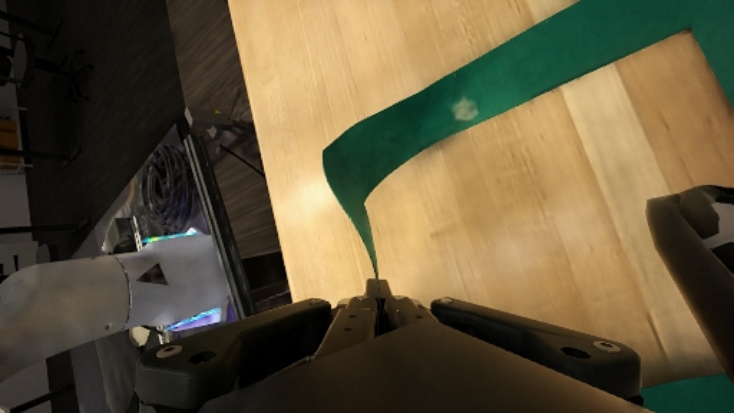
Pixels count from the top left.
[request] Farther one, the spot at pixel (320, 317) or the spot at pixel (531, 86)?
[reply] the spot at pixel (531, 86)
[request] Say the depth of the spot at pixel (439, 205).
[reply] 200 millimeters
[request] Is it the spot at pixel (472, 243) or the spot at pixel (350, 109) that's farther from the camera?
[reply] the spot at pixel (350, 109)
[request] Say the depth of the spot at pixel (417, 63).
[reply] 207 millimeters
[request] Report the depth value at the spot at pixel (138, 261).
[reply] 387 millimeters
[request] Say how far the spot at pixel (320, 317) is from the spot at pixel (531, 86).
[reply] 182 millimeters
